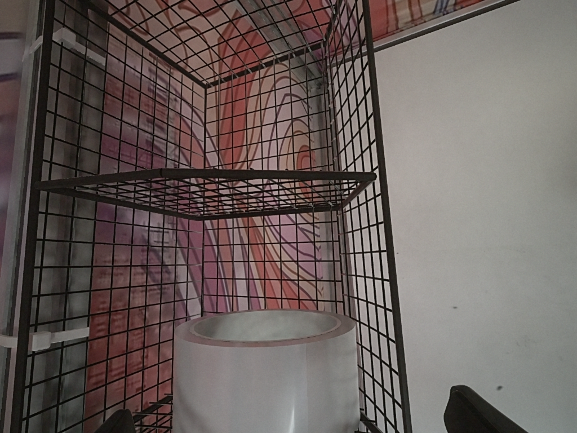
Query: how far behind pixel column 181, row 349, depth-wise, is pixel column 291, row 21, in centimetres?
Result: 31.9 centimetres
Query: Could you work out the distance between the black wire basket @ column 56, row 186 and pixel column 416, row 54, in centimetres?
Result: 47.7 centimetres
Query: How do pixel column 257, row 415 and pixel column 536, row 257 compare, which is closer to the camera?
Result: Pixel column 257, row 415
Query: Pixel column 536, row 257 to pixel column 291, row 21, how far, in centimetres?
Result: 44.0 centimetres
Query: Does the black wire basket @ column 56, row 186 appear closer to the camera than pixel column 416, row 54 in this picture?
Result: Yes
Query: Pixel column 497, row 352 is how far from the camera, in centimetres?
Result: 36.7 centimetres
